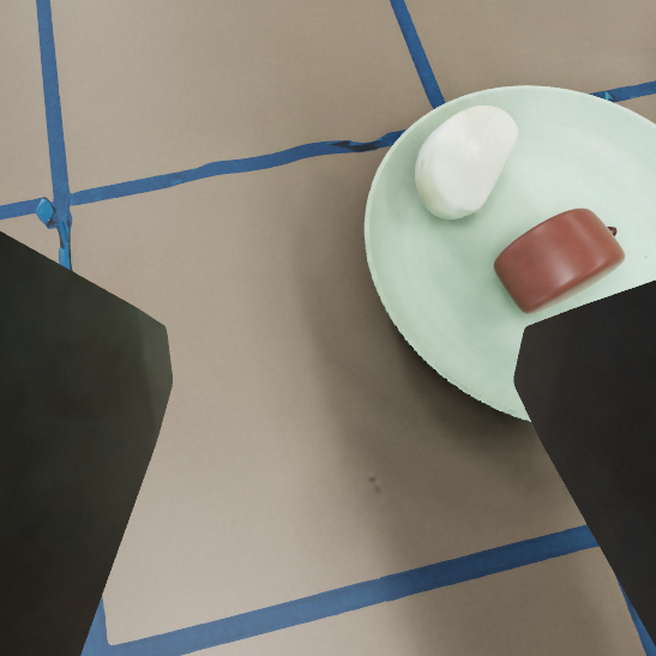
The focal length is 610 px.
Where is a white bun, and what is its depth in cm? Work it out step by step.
Location: (475, 155)
Edge pixels: (434, 214), (488, 105)
Size in the image = √((488 - 434)² + (214 - 105)²) = 122 px
Actual size ≈ 6.4 cm
Distance from the camera = focal length × actual size / size in the image = 610 × 6.4 / 122 = 32.0 cm
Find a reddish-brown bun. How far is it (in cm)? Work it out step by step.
Location: (589, 253)
Edge pixels: (538, 223), (580, 292)
Size in the image = √((580 - 538)² + (292 - 223)²) = 81 px
Actual size ≈ 4.1 cm
Distance from the camera = focal length × actual size / size in the image = 610 × 4.1 / 81 = 30.9 cm
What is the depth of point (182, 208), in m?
0.361
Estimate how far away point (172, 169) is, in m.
0.371
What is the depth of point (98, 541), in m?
0.069
